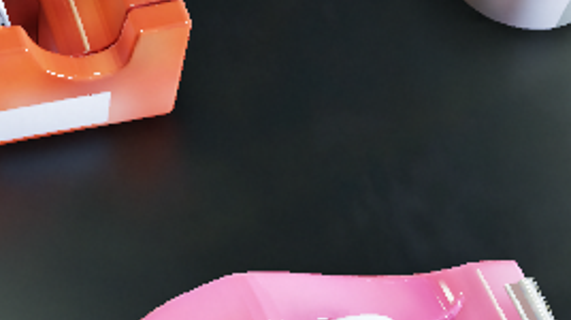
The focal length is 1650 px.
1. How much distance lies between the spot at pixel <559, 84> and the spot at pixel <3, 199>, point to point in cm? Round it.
roughly 15 centimetres
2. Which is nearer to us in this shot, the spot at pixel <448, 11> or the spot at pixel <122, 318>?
The spot at pixel <122, 318> sits closer.
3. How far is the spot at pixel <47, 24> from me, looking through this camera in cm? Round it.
Roughly 39 centimetres from the viewpoint.
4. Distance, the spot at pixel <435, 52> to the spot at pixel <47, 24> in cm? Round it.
approx 10 centimetres
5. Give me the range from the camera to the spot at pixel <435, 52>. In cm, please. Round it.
It's about 43 centimetres away.
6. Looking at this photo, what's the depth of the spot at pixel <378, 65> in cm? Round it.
Roughly 42 centimetres from the viewpoint.
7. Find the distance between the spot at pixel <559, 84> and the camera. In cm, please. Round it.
Somewhere near 43 centimetres.
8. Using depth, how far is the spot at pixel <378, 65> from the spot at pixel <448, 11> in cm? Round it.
I get 3 centimetres.
